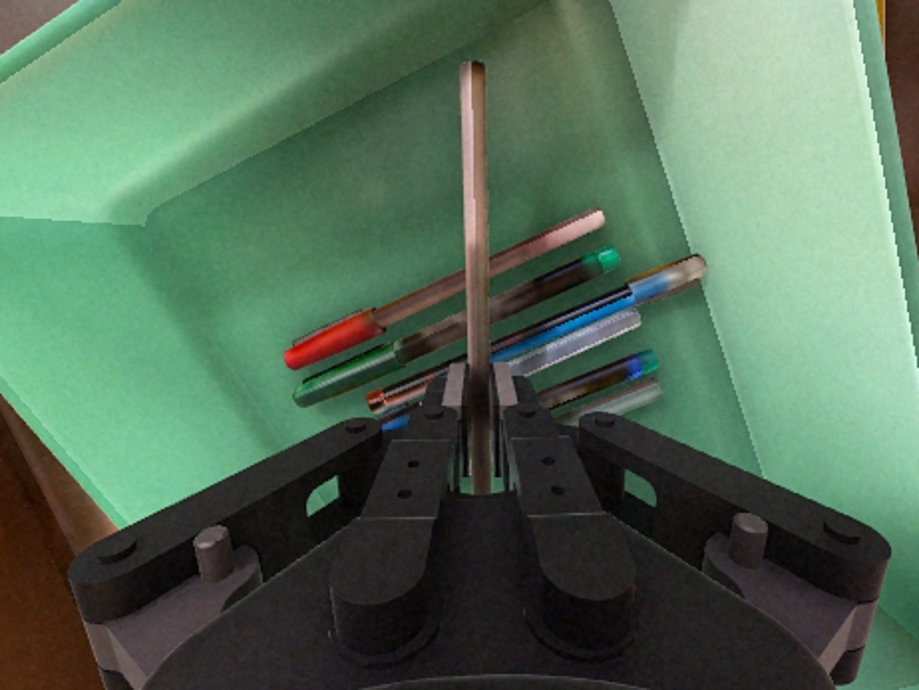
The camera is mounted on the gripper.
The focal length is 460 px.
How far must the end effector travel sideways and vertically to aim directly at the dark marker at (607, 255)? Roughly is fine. right: 2 in, then up: 2 in
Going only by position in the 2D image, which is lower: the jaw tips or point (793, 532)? point (793, 532)
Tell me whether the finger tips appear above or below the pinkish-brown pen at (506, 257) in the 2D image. below
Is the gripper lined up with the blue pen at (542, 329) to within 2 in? yes
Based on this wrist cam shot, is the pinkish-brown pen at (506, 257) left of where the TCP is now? no
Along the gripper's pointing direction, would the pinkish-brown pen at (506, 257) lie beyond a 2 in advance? no
